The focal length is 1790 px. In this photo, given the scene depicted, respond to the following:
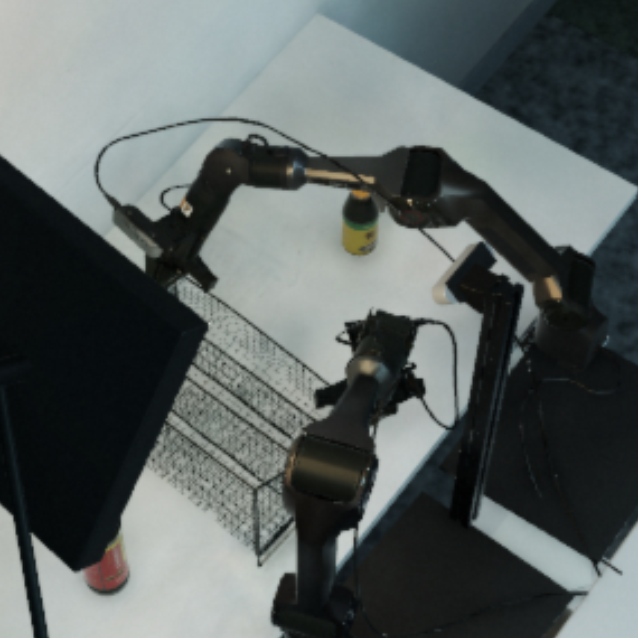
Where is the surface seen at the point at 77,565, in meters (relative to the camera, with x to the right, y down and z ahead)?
(-0.207, 0.211, 1.517)

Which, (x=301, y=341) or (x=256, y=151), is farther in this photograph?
(x=301, y=341)

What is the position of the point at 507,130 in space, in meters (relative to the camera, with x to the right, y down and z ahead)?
(0.289, -0.289, 2.794)

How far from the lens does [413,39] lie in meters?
3.355

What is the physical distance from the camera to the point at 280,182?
233.3 centimetres

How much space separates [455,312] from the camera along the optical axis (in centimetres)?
261.4

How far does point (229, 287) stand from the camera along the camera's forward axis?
8.637 feet

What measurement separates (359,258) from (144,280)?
124.0cm

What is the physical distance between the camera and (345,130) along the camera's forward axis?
2.792 metres

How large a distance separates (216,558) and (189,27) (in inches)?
29.91

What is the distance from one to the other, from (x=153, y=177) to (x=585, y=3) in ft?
5.052

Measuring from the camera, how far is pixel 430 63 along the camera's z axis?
138.05 inches

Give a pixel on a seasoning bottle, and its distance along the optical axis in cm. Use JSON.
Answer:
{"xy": [366, 220], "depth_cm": 258.6}

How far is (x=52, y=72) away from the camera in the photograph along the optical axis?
2311 millimetres

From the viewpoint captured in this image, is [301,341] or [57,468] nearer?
[57,468]

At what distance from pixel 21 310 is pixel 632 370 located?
1254mm

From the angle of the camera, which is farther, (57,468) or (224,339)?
(224,339)

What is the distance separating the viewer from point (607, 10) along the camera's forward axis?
3924 millimetres
